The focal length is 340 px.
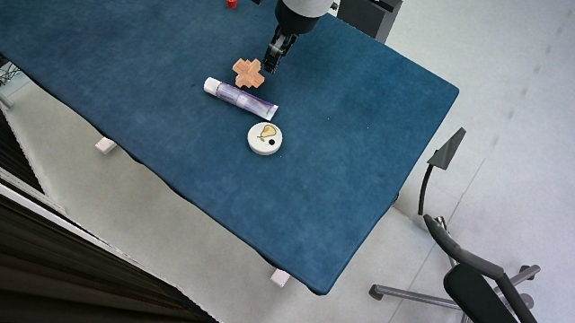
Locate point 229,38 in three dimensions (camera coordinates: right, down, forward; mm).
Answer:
(-144, -308, 855)

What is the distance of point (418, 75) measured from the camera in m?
0.845

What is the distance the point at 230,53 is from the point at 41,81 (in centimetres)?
41.9

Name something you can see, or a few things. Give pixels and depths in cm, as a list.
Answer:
- white round disc (267,139): 71.1 cm
- light wooden cross-shaped puzzle (243,68): 74.8 cm

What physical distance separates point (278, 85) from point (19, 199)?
53.8 cm

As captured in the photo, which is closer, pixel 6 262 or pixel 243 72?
pixel 6 262

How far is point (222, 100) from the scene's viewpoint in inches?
30.30

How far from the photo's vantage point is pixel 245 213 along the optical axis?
656mm

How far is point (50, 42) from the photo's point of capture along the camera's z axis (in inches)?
31.77

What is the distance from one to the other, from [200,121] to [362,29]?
0.592 m

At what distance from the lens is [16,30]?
81.5cm

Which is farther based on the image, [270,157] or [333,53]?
[333,53]

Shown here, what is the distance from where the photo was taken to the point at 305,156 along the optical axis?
72.1cm

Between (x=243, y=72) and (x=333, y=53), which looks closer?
(x=243, y=72)

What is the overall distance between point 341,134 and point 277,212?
22.9 centimetres

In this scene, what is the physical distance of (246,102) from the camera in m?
0.742

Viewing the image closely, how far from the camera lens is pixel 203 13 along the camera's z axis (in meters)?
0.885

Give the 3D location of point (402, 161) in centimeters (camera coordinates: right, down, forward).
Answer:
(24.4, 0.1, 73.2)
